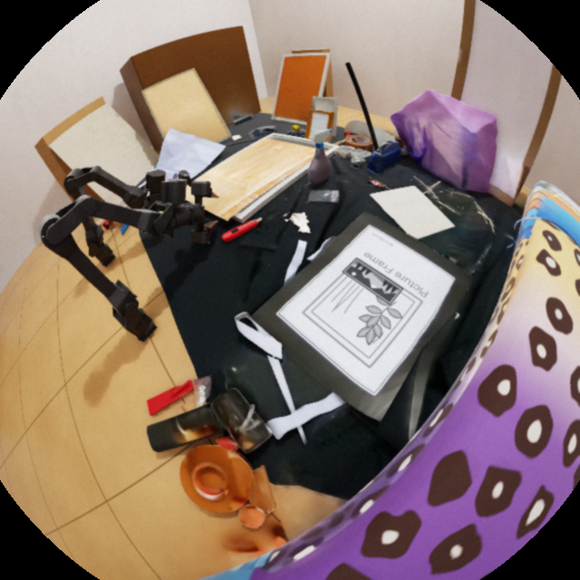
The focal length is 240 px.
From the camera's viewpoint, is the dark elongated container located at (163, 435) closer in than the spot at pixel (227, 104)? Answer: Yes.
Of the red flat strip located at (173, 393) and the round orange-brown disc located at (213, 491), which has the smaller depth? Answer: The round orange-brown disc.
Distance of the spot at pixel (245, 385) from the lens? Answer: 486 millimetres.
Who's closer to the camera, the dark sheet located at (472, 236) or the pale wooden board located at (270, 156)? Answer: The dark sheet.
